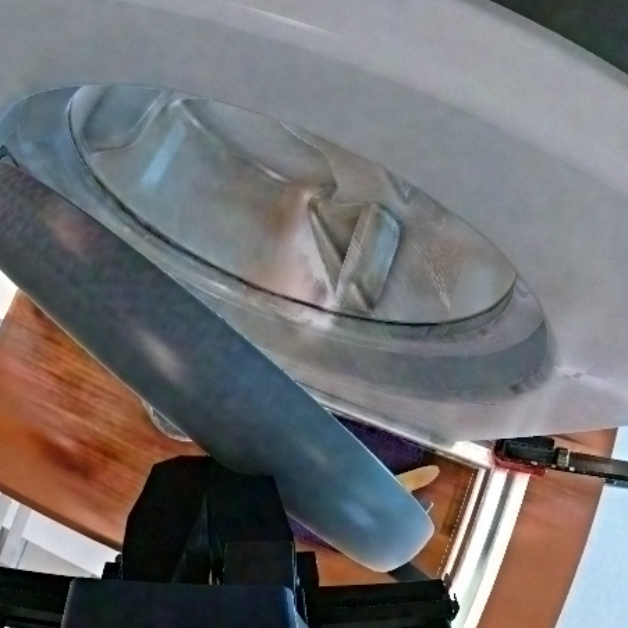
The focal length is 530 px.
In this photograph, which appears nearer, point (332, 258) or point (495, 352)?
point (495, 352)

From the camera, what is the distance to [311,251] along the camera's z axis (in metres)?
0.38

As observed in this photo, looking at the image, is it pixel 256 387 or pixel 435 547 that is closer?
pixel 256 387

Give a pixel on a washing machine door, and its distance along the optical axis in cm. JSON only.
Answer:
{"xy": [6, 205], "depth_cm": 12.3}

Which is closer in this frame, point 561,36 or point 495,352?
point 561,36

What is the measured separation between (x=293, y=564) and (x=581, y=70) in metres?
0.11

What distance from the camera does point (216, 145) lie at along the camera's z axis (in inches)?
14.22

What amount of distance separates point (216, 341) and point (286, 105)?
5.4cm

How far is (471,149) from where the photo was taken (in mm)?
102

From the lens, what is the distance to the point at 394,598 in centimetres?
9.6

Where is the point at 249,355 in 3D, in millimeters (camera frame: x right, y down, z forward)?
(-14, 9, 114)

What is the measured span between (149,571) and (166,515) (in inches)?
0.61

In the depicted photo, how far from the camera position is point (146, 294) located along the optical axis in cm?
11.1

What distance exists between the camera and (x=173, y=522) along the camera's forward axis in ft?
0.32

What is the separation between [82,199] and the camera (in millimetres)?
286

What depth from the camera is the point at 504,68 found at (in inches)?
3.49

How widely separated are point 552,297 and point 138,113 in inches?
8.77

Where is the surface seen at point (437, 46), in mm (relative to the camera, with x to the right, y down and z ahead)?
(24, -49, 88)
